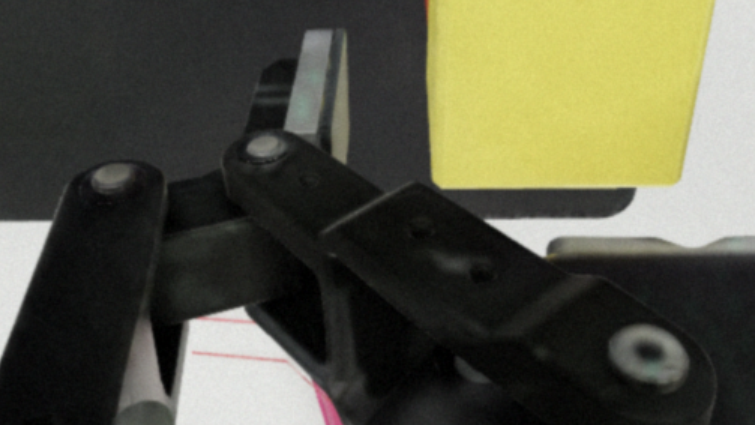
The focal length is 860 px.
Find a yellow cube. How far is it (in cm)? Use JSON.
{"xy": [611, 35], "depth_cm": 15.5}
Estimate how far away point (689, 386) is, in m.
0.067
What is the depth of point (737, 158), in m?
0.467
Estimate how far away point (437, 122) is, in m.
0.165
